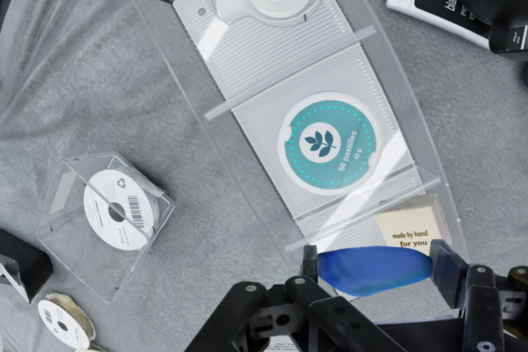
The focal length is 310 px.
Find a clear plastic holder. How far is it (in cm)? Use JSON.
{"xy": [108, 279], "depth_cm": 24.7}
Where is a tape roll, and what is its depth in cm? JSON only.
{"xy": [278, 12], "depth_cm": 17.6}
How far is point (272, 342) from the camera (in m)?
0.299
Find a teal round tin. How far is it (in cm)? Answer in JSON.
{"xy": [350, 139], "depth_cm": 22.0}
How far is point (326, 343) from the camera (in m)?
0.093
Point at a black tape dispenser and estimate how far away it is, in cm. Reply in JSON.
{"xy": [24, 271], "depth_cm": 26.9}
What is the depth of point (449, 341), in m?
0.075
